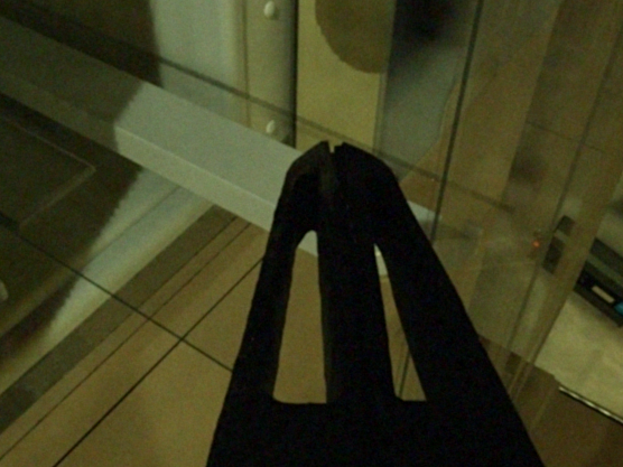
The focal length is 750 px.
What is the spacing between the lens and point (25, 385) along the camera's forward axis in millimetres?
365

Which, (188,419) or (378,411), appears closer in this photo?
(378,411)

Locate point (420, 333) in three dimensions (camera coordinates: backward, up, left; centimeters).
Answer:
(-10.1, -1.3, -1.4)

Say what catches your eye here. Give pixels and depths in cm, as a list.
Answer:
- charger [603,270]: 135.0 cm

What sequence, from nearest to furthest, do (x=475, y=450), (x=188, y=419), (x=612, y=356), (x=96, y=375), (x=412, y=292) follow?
(x=475, y=450)
(x=412, y=292)
(x=96, y=375)
(x=188, y=419)
(x=612, y=356)

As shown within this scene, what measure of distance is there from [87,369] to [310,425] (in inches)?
15.95

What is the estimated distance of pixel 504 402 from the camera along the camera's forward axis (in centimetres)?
7.7

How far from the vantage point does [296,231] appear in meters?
0.117

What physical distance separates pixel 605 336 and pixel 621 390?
0.473 feet

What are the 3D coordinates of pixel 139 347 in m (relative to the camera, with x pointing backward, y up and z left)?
(-0.491, -0.075, 0.113)

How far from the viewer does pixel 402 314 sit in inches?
4.30

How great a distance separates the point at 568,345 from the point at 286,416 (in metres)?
1.614

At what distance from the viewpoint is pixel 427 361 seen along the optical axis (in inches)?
3.94

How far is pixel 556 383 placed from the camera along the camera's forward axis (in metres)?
1.663

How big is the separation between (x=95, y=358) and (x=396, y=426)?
1.339ft

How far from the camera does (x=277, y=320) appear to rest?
10.2 cm

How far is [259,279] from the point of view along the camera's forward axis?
0.093 m

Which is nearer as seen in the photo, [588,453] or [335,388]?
[335,388]
